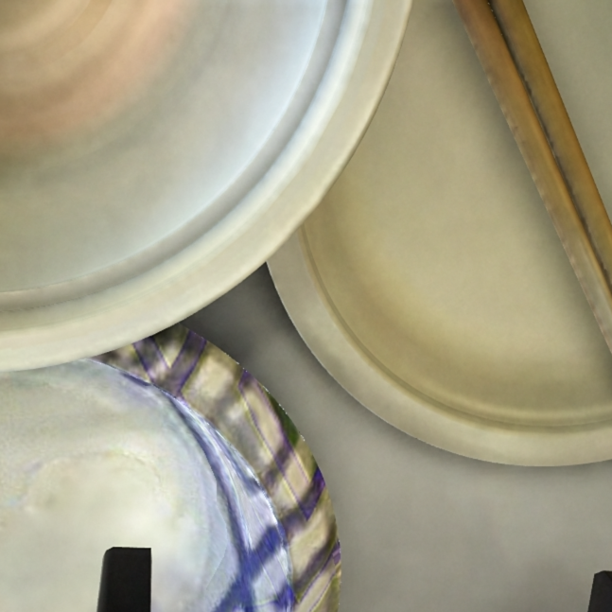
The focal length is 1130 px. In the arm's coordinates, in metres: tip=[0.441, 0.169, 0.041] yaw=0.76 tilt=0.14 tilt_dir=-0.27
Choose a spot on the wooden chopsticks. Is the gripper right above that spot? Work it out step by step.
Wooden chopsticks: at (497, 65)
Going straight down, the gripper lands at: (253, 336)
Offset right in the picture: about 0.042 m
Offset up in the picture: about 0.068 m
Picture right, in the arm's axes = (cos(yaw), sin(yaw)) = (cos(0.76), sin(0.76)) = (0.725, 0.689)
Picture up, in the arm's axes = (-sin(yaw), cos(yaw)) = (-0.689, 0.725)
Move = offset right * picture right + offset up * picture up = 0.042 * (0.725, 0.689) + 0.068 * (-0.689, 0.725) = (-0.016, 0.078) m
New position = tip + move = (0.441, 0.169) + (-0.016, 0.078) = (0.425, 0.247) m
Length of the move = sqrt((-0.016)^2 + 0.078^2) = 0.080 m
Lined up (within 0.02 m)? 0.080 >= 0.02, so no
